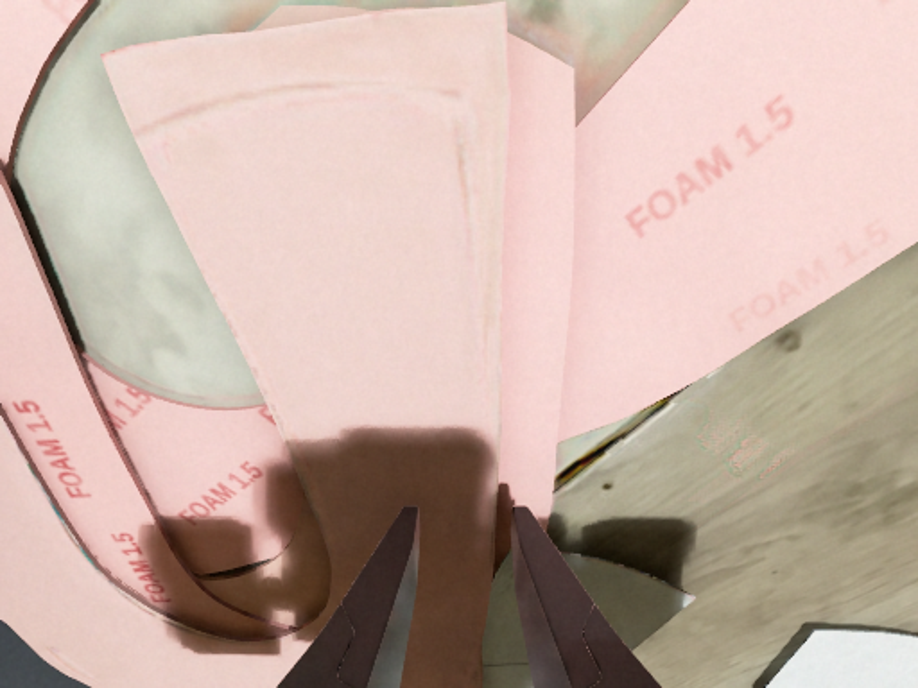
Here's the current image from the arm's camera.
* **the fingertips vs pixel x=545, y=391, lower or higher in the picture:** lower
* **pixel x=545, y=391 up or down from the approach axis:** up
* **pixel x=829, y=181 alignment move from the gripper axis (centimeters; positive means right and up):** 8.4, 8.6
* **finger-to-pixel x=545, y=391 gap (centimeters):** 4.2
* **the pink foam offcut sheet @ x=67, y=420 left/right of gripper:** left
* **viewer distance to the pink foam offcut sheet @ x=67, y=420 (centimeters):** 14.1
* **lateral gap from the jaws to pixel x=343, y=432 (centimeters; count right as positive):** -3.6
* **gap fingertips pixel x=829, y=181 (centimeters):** 12.2
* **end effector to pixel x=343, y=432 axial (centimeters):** 1.7
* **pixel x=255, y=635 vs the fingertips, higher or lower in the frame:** lower
